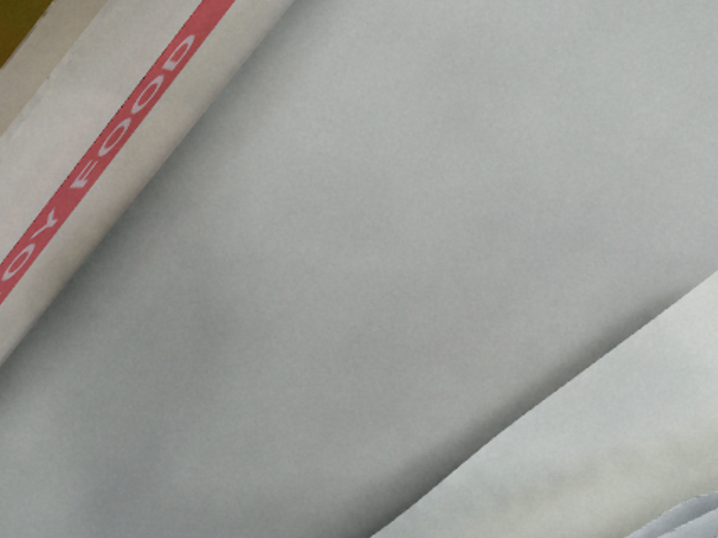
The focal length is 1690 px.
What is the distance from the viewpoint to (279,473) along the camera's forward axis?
0.724 feet

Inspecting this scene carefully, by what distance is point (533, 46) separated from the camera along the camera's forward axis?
0.21m

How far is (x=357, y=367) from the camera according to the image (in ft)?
0.72

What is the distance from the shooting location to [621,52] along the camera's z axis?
0.21m

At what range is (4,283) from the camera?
0.19 m

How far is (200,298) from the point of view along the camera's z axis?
22.1 cm

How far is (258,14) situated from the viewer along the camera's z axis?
205 millimetres

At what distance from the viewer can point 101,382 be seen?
0.734ft

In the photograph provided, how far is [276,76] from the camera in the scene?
0.715ft
